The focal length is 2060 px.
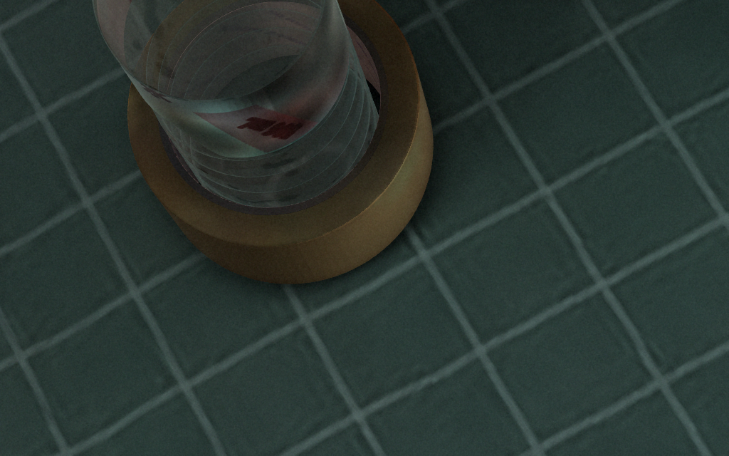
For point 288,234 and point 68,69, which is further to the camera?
point 68,69

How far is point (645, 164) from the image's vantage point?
27.98 inches

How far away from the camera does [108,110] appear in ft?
2.43

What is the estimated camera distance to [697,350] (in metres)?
0.69

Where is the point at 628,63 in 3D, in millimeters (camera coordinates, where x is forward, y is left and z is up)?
(722, -92, 58)

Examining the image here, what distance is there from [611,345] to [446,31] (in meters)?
0.13

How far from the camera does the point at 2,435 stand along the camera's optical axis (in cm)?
71.2

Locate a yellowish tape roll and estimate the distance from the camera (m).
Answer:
(253, 235), 0.667 m

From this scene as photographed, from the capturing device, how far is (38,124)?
742mm

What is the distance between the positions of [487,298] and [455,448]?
0.05 m

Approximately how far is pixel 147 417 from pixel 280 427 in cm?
4.6

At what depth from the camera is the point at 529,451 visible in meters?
0.69

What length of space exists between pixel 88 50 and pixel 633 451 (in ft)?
0.80

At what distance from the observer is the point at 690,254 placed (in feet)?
2.30

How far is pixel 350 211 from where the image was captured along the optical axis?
26.20 inches

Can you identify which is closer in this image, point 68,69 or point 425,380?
point 425,380

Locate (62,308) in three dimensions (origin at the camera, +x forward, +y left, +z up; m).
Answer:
(0.722, 0.106, -0.028)
